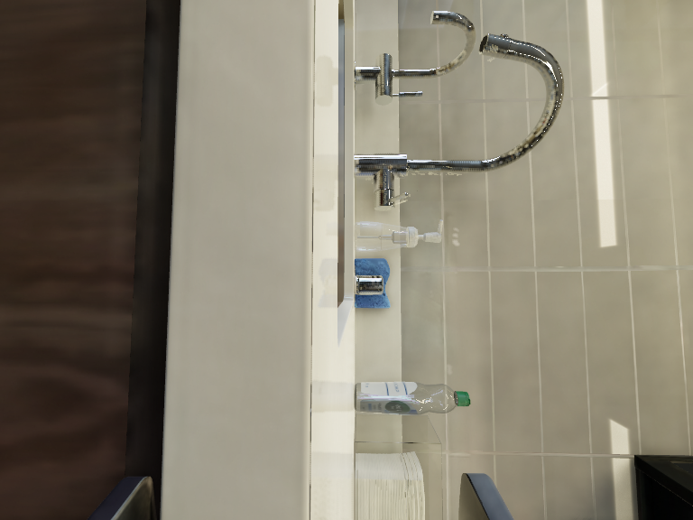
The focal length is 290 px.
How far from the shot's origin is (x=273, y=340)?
7.8 centimetres

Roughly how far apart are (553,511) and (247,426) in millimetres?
887

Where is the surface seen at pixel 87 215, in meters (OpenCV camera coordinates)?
(-0.082, -0.014, 0.093)

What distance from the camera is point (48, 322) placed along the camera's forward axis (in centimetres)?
9.1

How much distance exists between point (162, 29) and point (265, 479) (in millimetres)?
150

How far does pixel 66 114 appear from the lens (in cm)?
9.6

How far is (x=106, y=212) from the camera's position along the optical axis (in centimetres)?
9.3

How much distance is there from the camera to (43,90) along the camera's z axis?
0.097m

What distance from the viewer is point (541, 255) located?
671mm

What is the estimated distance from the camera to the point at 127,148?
0.308ft

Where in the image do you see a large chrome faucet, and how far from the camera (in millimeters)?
(503, 51), 473 millimeters

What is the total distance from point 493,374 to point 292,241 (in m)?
0.722

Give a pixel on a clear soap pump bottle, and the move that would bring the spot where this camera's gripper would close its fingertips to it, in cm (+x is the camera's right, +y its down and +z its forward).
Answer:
(368,235), offset (5.5, -11.7, 50.4)

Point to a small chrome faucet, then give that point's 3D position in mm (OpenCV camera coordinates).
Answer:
[384, 83], at (81, -374, 620)

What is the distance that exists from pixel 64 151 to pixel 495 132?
0.793 metres

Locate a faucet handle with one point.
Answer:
(383, 201)

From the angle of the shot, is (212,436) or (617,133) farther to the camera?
(617,133)

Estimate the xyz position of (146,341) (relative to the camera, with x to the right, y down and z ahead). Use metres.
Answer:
(-0.065, 0.027, 0.096)

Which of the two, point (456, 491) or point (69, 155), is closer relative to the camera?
point (69, 155)

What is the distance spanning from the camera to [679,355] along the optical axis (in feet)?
2.112
